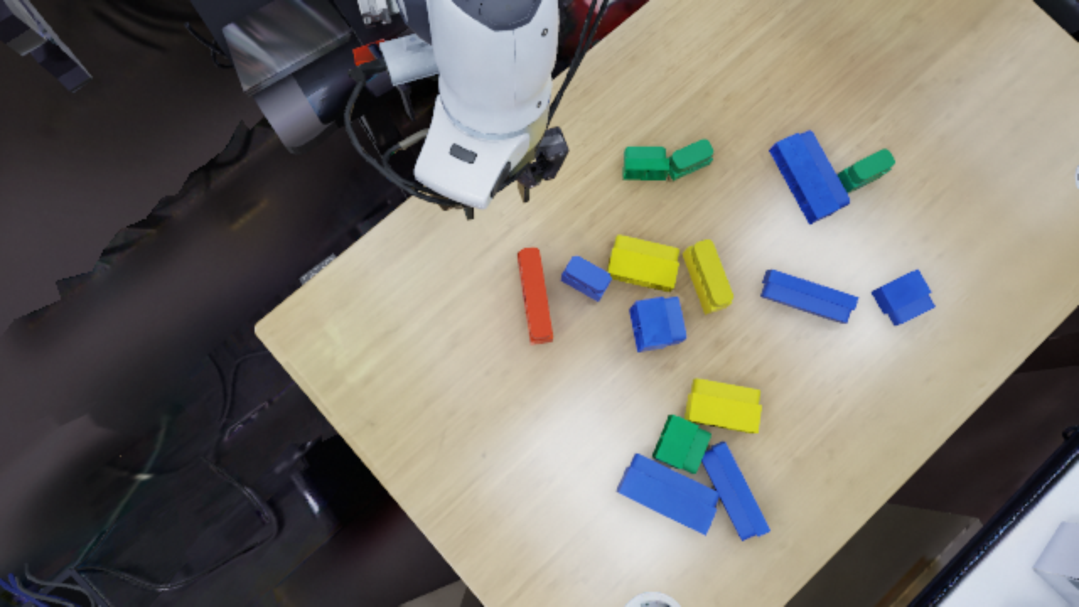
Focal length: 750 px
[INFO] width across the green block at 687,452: 6 cm
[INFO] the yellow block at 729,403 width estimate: 6 cm
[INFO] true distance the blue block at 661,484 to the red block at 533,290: 31 cm
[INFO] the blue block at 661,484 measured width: 6 cm
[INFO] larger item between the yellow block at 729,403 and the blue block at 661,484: The blue block
